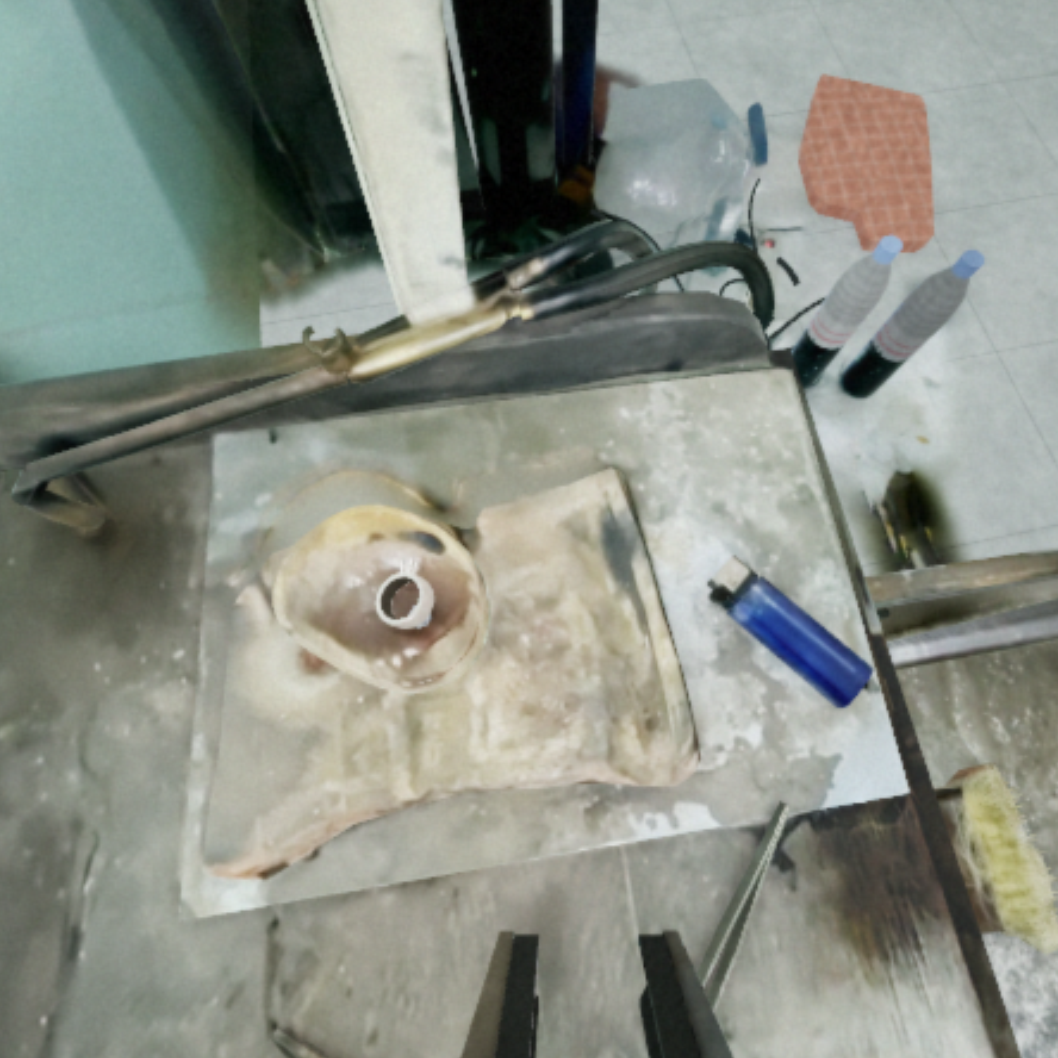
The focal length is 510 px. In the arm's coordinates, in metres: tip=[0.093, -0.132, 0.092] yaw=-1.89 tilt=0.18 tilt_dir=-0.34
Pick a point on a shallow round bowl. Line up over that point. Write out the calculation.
Shallow round bowl: at (330, 563)
Spot straight below the gripper: (581, 886)
Offset right in the image ≈ -0.108 m
Offset up in the image ≈ 0.132 m
Image right, in the arm's axes = (cos(yaw), sin(yaw)) = (cos(-1.89), sin(-1.89)) = (-0.314, -0.949)
Image up, in the arm's axes = (-sin(yaw), cos(yaw)) = (0.949, -0.314)
Move = offset right · image right + offset up · image up = -0.108 · (-0.314, -0.949) + 0.132 · (0.949, -0.314) = (0.159, 0.061) m
Goal = tip + move = (0.093, -0.132) + (0.159, 0.061) = (0.252, -0.071) m
Length of the move = √(0.159² + 0.061²) = 0.170 m
Already lined up (within 0.02 m)? 0.170 ≥ 0.02, so no
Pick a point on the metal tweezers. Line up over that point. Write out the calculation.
Metal tweezers: at (749, 894)
Spot straight below the gripper: (581, 886)
Offset right in the image ≈ 0.069 m
Offset up in the image ≈ 0.000 m
Image right, in the arm's axes = (cos(yaw), sin(yaw)) = (cos(-1.89), sin(-1.89)) = (-0.314, -0.949)
Image up, in the arm's axes = (-sin(yaw), cos(yaw)) = (0.949, -0.314)
Move = offset right · image right + offset up · image up = 0.069 · (-0.314, -0.949) + 0.000 · (0.949, -0.314) = (-0.022, -0.065) m
Goal = tip + move = (0.093, -0.132) + (-0.022, -0.065) = (0.071, -0.197) m
Length of the move = √((-0.022)² + (-0.065)²) = 0.069 m
Already lined up (within 0.02 m)? 0.069 ≥ 0.02, so no
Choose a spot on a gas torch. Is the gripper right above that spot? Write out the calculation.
Gas torch: at (387, 358)
Spot straight below the gripper: (581, 886)
Offset right in the image ≈ -0.086 m
Offset up in the image ≈ 0.221 m
Image right, in the arm's axes = (cos(yaw), sin(yaw)) = (cos(-1.89), sin(-1.89)) = (-0.314, -0.949)
Image up, in the arm's axes = (-sin(yaw), cos(yaw)) = (0.949, -0.314)
Move = offset right · image right + offset up · image up = -0.086 · (-0.314, -0.949) + 0.221 · (0.949, -0.314) = (0.237, 0.012) m
Goal = tip + move = (0.093, -0.132) + (0.237, 0.012) = (0.330, -0.120) m
Length of the move = √(0.237² + 0.012²) = 0.237 m
Lined up (within 0.02 m)? 0.237 ≥ 0.02, so no
